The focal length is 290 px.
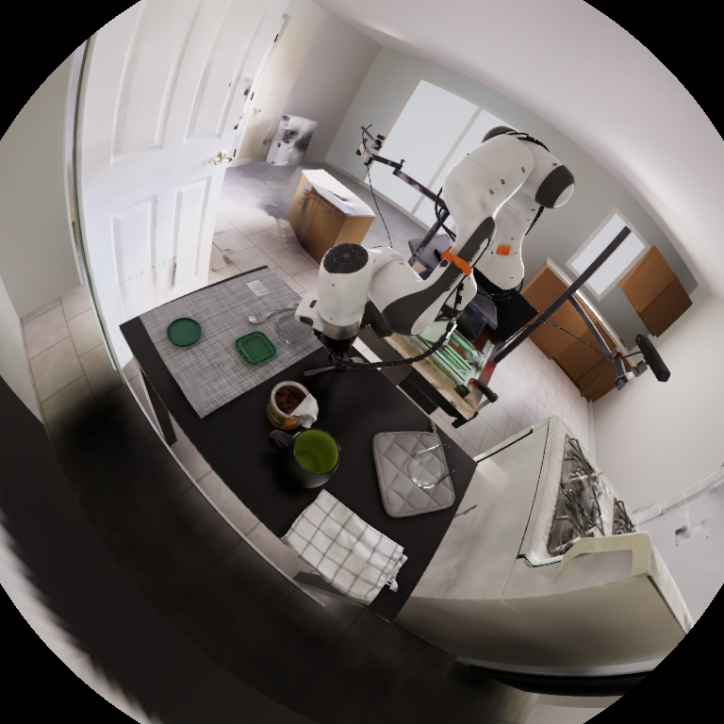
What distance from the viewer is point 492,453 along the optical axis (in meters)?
1.02

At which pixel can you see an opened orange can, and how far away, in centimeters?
(301, 415), 55.0 centimeters

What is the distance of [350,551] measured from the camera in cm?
47.5

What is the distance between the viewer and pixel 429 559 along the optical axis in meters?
0.54

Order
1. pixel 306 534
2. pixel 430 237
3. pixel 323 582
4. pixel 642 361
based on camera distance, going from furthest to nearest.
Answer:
pixel 430 237 > pixel 323 582 > pixel 642 361 > pixel 306 534

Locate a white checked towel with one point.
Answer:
(330, 552)

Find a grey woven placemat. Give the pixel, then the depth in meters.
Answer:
[220, 314], 0.689 meters

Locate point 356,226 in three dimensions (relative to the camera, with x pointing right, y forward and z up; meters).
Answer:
(-0.040, 2.101, 1.048)

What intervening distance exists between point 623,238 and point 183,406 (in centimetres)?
134.4

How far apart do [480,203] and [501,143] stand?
0.12 meters

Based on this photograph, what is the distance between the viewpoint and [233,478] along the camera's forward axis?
19.11 inches

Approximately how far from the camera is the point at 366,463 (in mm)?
629

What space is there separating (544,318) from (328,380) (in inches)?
32.61

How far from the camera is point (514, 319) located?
1.19m

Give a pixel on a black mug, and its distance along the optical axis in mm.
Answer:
(310,451), 577 mm

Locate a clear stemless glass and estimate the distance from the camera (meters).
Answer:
[440,458], 0.643 meters

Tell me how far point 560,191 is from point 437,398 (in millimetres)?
734

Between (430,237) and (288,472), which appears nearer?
(288,472)

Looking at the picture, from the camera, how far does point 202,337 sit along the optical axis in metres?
0.63

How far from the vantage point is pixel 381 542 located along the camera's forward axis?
1.649ft

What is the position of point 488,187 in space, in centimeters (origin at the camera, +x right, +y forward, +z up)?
(20.3, 38.0, 28.0)

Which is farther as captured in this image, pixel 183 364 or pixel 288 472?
pixel 183 364
